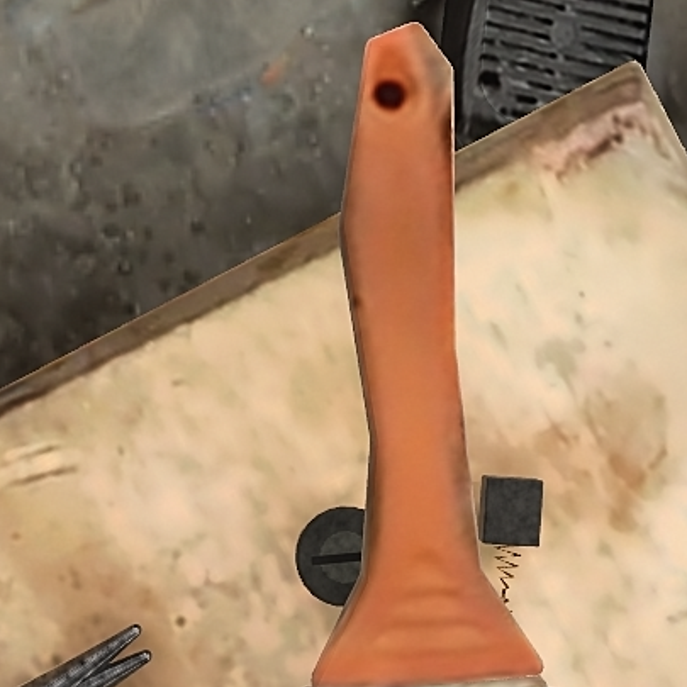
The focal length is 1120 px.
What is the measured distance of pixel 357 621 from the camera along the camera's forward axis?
21.7cm

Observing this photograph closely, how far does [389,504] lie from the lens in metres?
0.22

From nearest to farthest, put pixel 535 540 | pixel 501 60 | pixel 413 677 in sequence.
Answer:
1. pixel 413 677
2. pixel 535 540
3. pixel 501 60

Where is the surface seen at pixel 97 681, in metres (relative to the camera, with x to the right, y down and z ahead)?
(-0.057, 0.078, 0.261)

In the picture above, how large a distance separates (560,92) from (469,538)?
0.812ft

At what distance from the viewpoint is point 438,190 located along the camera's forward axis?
22.0cm

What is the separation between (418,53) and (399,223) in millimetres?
34

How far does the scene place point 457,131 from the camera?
439 mm

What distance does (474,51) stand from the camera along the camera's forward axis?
0.42m

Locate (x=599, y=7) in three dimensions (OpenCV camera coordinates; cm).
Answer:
(9.7, -12.7, 42.1)

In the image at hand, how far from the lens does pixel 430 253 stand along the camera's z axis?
219 millimetres

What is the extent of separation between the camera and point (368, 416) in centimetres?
22.1

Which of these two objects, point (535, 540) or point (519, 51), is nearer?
point (535, 540)

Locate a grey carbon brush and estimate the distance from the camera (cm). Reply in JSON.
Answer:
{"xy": [518, 523], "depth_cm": 26.9}

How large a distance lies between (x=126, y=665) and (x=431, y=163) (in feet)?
0.45

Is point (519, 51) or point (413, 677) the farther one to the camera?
point (519, 51)

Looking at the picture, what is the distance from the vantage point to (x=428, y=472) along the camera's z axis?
0.22 metres

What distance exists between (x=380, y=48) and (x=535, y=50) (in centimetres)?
21.6
